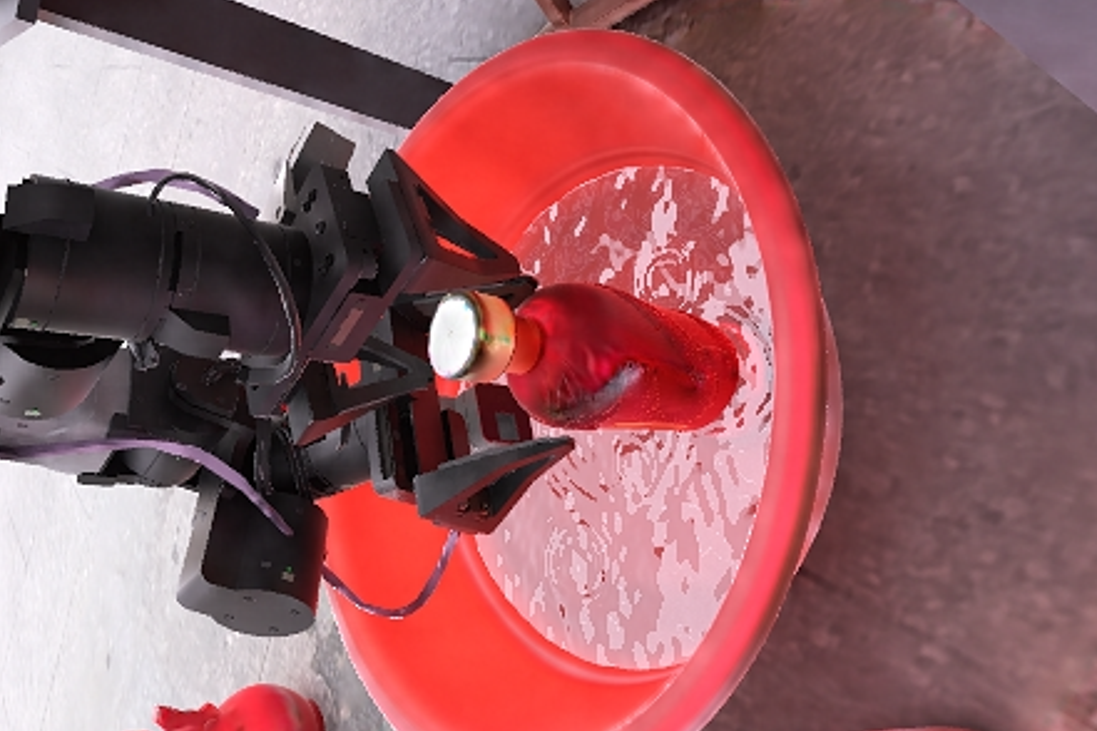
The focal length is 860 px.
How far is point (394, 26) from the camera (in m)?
1.035
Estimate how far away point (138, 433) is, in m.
0.449
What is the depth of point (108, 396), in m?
0.449
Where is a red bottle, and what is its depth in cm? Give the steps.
Pixel: (600, 361)
Edges: (603, 429), (638, 298)
Span in the image = sqrt((638 - 603)**2 + (429 - 298)**2) = 136 px
True span ~ 7.6 cm
Distance = focal length * true span / span in the image = 860 * 7.6 / 136 = 48.1 cm
